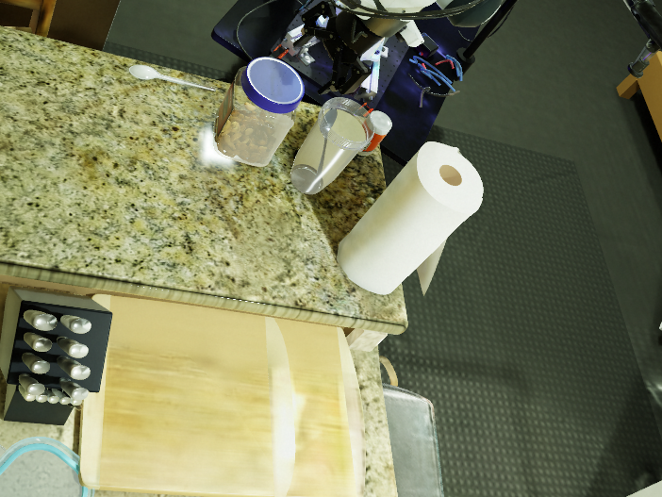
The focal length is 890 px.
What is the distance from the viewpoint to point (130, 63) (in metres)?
1.660

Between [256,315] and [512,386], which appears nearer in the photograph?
[256,315]

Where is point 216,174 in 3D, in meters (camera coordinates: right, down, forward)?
(-0.209, -0.134, 1.609)

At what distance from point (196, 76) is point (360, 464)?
79.2cm

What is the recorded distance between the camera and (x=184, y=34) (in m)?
3.185

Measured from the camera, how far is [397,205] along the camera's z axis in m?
1.468

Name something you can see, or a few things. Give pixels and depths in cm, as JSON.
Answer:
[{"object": "wooden cutting board", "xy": [155, 432], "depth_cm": 139.5}, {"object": "knife block", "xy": [62, 362], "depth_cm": 115.9}, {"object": "white paper towel roll", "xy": [406, 225], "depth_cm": 146.6}, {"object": "tall clear plastic container", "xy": [318, 157], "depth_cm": 158.3}]

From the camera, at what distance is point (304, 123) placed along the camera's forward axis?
5.848 ft

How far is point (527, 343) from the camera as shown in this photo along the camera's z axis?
10.228 feet

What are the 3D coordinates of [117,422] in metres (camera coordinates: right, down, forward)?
(-0.331, 0.270, 1.376)

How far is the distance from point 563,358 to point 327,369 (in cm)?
176.3

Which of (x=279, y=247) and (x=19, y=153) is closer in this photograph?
(x=19, y=153)

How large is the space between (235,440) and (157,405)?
5.52 inches

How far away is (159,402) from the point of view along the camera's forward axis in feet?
4.676

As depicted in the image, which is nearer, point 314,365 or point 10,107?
point 10,107

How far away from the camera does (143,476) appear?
1.350 m

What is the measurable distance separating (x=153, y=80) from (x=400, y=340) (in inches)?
57.77

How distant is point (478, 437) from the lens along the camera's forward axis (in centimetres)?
280.8
